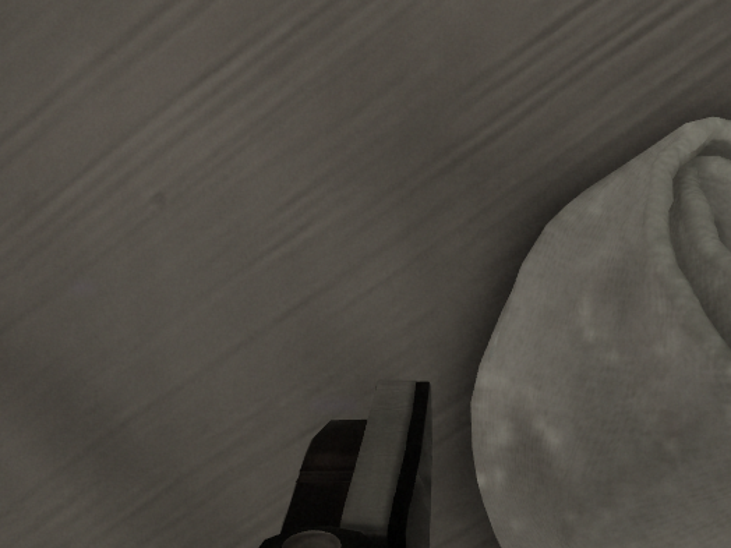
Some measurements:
Point (475, 56) or point (611, 367), which one's closer?
=> Point (611, 367) is the nearer one.
How far does the camera sit from point (18, 41)? Round it.
=> It's about 22 centimetres away.
Tell me the distance between the camera and point (268, 304). Round it.
=> Looks like 23 centimetres.
Point (582, 451): more than 8 centimetres from the lens or not? True or false?
=> True
Quick check: how far is point (32, 11) from point (475, 56)? Round it.
=> Around 7 centimetres.
